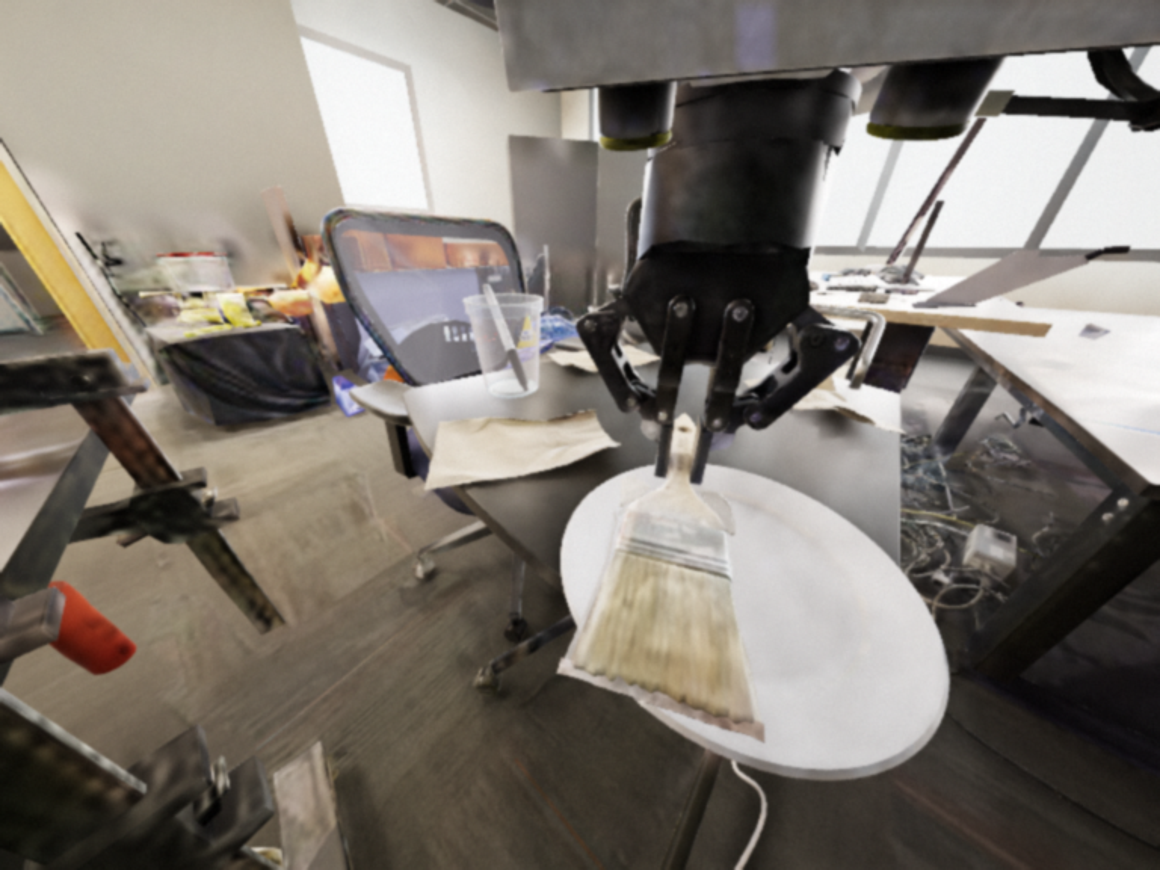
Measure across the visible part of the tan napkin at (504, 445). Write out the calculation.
Physical size ~ 16.2 cm
Opposite edges: (433, 455), (604, 431)
Apparent size = sqrt((604 - 433)**2 + (455 - 431)**2) = 173 px
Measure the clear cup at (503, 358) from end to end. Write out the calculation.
Physical size ~ 13.7 cm
Opposite edges: (503, 293), (503, 397)
Apparent size = 397 - 293 = 104 px
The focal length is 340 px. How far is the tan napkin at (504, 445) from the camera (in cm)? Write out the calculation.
Distance from the camera = focal length * physical size / apparent size = 340 * 16.2 / 173 = 31.8 cm
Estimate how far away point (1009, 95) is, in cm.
11.0
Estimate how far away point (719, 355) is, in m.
0.17
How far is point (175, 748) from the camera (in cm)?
10.7
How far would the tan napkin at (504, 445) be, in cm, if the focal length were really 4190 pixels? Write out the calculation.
Distance from the camera = focal length * physical size / apparent size = 4190 * 16.2 / 173 = 392.4 cm
